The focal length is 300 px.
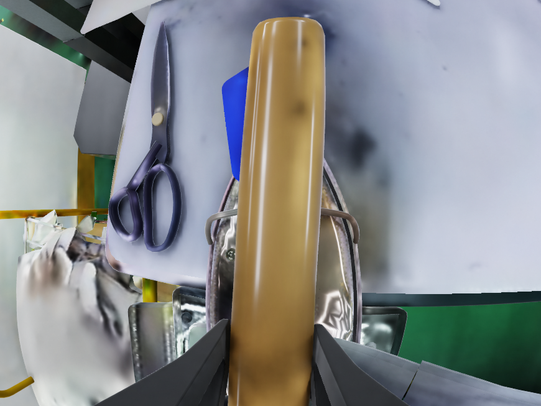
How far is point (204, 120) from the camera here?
0.256 m

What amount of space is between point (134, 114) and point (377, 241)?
25.4cm

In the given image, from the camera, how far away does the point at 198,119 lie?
10.12 inches

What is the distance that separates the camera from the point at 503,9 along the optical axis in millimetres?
207

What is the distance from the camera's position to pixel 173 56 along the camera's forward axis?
0.861ft

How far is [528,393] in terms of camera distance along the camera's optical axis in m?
0.067

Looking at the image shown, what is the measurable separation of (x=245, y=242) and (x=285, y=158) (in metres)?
0.029

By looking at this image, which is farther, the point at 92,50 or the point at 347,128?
the point at 92,50

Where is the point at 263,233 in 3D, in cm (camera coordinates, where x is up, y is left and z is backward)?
(-0.9, 0.2, -9.2)

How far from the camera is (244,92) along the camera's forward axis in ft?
0.397

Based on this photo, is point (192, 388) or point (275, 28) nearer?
point (192, 388)

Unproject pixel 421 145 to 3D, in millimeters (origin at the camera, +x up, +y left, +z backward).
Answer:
(49, -126, -226)

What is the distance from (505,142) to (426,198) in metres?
0.101

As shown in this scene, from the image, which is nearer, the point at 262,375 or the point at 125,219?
the point at 262,375

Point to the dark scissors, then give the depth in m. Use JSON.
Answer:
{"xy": [161, 107], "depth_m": 0.254}

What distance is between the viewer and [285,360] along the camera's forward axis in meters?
0.087

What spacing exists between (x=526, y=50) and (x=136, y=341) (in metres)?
0.519

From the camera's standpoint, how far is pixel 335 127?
0.238m
